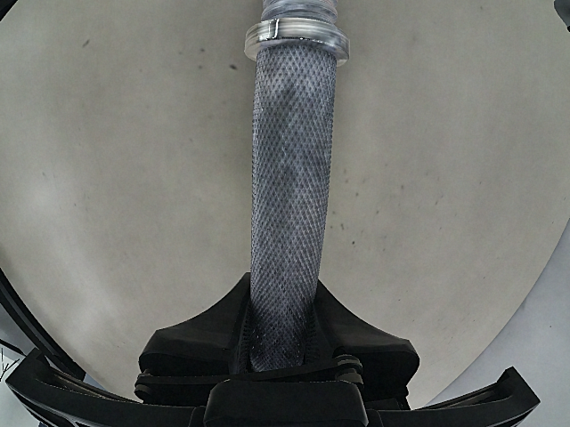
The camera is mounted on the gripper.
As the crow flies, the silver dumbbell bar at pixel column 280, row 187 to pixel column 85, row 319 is 27.9 cm.
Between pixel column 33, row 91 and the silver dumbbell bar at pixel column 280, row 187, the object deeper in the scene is pixel column 33, row 91.
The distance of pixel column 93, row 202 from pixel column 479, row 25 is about 27.0 cm.
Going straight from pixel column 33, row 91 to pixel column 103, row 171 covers 8.1 cm.
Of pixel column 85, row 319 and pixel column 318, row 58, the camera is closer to pixel column 318, row 58.
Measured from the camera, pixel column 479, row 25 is 9.3 cm away.
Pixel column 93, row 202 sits 13.7 cm from the camera.
